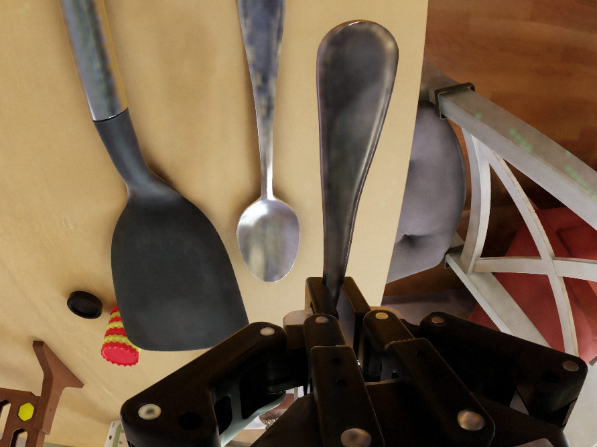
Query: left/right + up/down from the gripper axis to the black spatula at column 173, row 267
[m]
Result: Go 0.086 meters to the left and 0.016 meters down.
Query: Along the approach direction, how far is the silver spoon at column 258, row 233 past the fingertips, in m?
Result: Around 0.092 meters to go.
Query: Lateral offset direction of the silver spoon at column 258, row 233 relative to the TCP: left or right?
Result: I'm going with left.
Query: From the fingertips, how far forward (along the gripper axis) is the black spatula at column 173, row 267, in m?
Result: About 0.081 meters.
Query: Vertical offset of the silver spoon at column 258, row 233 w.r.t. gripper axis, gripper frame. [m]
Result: Roughly 0.003 meters up.
